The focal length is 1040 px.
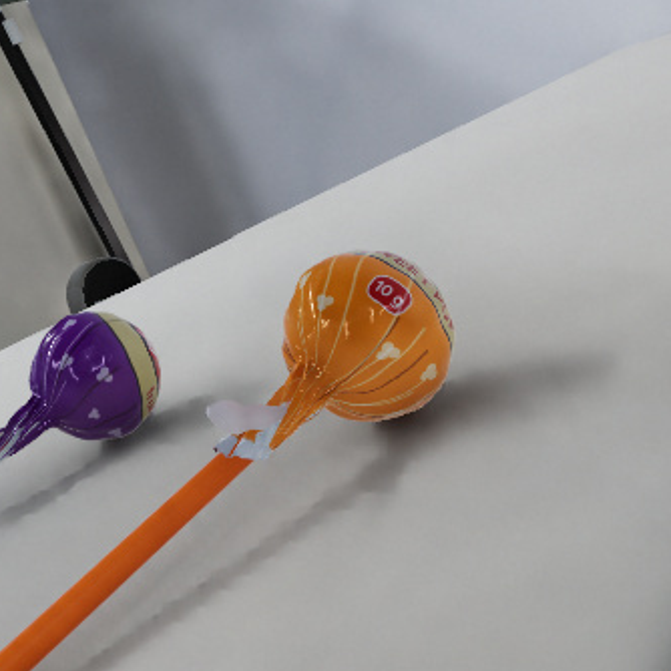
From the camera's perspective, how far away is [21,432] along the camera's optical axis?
202mm

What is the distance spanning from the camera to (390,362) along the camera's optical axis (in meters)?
0.144

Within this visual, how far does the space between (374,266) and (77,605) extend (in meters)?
0.060

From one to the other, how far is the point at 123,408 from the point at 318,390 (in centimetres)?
7.2

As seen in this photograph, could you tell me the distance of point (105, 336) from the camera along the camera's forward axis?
204mm

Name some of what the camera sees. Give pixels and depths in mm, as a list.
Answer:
- orange lollipop [342, 326]: 144 mm
- purple lollipop [91, 362]: 202 mm

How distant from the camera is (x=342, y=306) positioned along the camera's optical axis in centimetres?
14.4

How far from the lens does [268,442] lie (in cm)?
13.9

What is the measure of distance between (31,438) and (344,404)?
8.2 centimetres

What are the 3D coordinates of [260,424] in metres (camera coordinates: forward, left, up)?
(0.138, 0.010, -0.012)

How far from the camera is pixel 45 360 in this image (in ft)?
0.669

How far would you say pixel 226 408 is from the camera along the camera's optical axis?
135 millimetres

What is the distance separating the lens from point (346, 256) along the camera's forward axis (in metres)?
0.150

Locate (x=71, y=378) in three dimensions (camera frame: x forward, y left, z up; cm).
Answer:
(20.1, 5.0, -0.8)

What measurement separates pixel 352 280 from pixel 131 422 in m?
0.080
